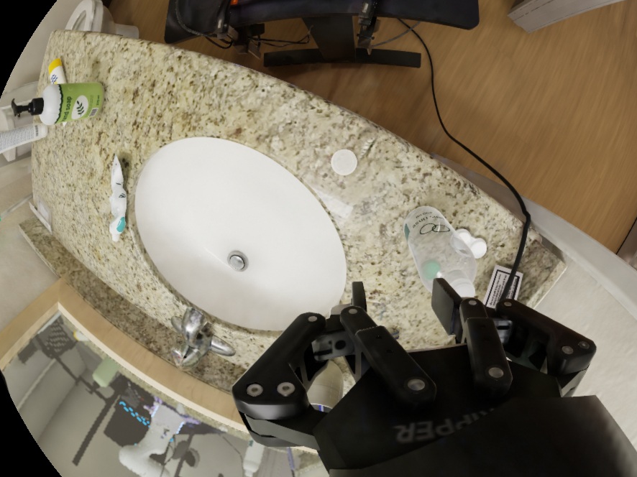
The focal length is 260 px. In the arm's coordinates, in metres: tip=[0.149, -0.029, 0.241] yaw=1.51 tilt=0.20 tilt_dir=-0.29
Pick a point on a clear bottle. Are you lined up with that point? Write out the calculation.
Clear bottle: at (438, 243)
Going straight down, the gripper lands at: (379, 204)
Gap right in the image: about 0.048 m
Gap up in the image: about -0.002 m
Image right, in the arm's axes = (cos(yaw), sin(yaw)) = (cos(1.51), sin(1.51)) = (0.061, 0.998)
Image up, in the arm's axes = (-sin(yaw), cos(yaw)) = (-0.998, 0.061)
Move = gap right * image right + gap up * image up = 0.048 * (0.061, 0.998) + (-0.002) * (-0.998, 0.061) = (0.005, 0.048) m
Target = tip + move = (0.149, -0.029) + (0.005, 0.048) = (0.154, 0.019) m
Length of the move = sqrt(0.005^2 + 0.048^2) = 0.048 m
Lined up (within 0.02 m)? 0.048 >= 0.02, so no
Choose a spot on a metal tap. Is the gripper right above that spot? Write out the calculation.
Metal tap: at (200, 338)
Going straight down, the gripper lands at: (379, 204)
Gap right in the image: about -0.332 m
Gap up in the image: about -0.243 m
Image right, in the arm's axes = (cos(yaw), sin(yaw)) = (cos(1.51), sin(1.51)) = (0.061, 0.998)
Image up, in the arm's axes = (-sin(yaw), cos(yaw)) = (-0.998, 0.061)
Move = gap right * image right + gap up * image up = -0.332 * (0.061, 0.998) + (-0.243) * (-0.998, 0.061) = (0.222, -0.346) m
Target = tip + move = (0.149, -0.029) + (0.222, -0.346) = (0.371, -0.375) m
Length of the move = sqrt(0.222^2 + (-0.346)^2) = 0.411 m
Lined up (within 0.02 m)? 0.411 >= 0.02, so no
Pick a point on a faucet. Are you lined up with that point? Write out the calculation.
Faucet: at (185, 355)
Going straight down, the gripper lands at: (379, 204)
Gap right in the image: about -0.344 m
Gap up in the image: about -0.246 m
Image right, in the arm's axes = (cos(yaw), sin(yaw)) = (cos(1.51), sin(1.51)) = (0.061, 0.998)
Image up, in the arm's axes = (-sin(yaw), cos(yaw)) = (-0.998, 0.061)
Move = gap right * image right + gap up * image up = -0.344 * (0.061, 0.998) + (-0.246) * (-0.998, 0.061) = (0.225, -0.358) m
Target = tip + move = (0.149, -0.029) + (0.225, -0.358) = (0.374, -0.387) m
Length of the move = sqrt(0.225^2 + (-0.358)^2) = 0.423 m
Lined up (within 0.02 m)? 0.423 >= 0.02, so no
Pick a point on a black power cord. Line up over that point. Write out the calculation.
Black power cord: at (510, 284)
Going straight down, the gripper lands at: (379, 204)
Gap right in the image: about 0.184 m
Gap up in the image: about -0.091 m
Image right, in the arm's axes = (cos(yaw), sin(yaw)) = (cos(1.51), sin(1.51)) = (0.061, 0.998)
Image up, in the arm's axes = (-sin(yaw), cos(yaw)) = (-0.998, 0.061)
Move = gap right * image right + gap up * image up = 0.184 * (0.061, 0.998) + (-0.091) * (-0.998, 0.061) = (0.102, 0.178) m
Target = tip + move = (0.149, -0.029) + (0.102, 0.178) = (0.251, 0.149) m
Length of the move = sqrt(0.102^2 + 0.178^2) = 0.205 m
Lined up to begin with (within 0.02 m)? 0.205 >= 0.02, so no
